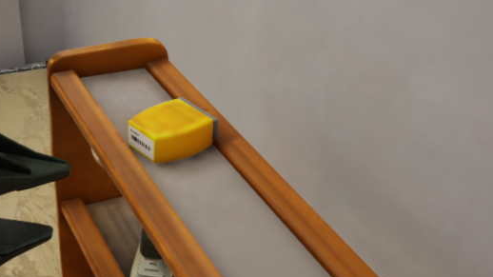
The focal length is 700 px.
**Determine the physical width of the small yellow box located at column 181, row 122.
(A) 6 cm (B) 3 cm**
A

**What depth would a depth sensor at the camera report for the small yellow box located at column 181, row 122?
(A) 91 cm (B) 49 cm**
B

